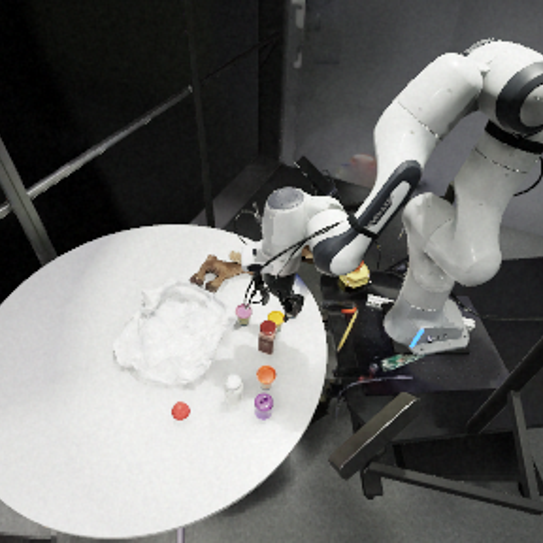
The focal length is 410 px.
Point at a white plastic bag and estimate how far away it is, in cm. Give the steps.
Pixel: (174, 312)
Opposite edges: (147, 384), (199, 286)
Span in the image = sqrt((199 - 147)^2 + (384 - 286)^2) = 111 px
Real span ≈ 32.2 cm
Distance from the camera = focal length * real span / span in the image = 410 * 32.2 / 111 = 118.9 cm
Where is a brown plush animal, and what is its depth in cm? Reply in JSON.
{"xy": [212, 266], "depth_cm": 133.2}
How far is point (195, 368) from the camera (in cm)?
107.7
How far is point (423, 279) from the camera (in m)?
0.970
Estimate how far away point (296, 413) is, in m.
1.038
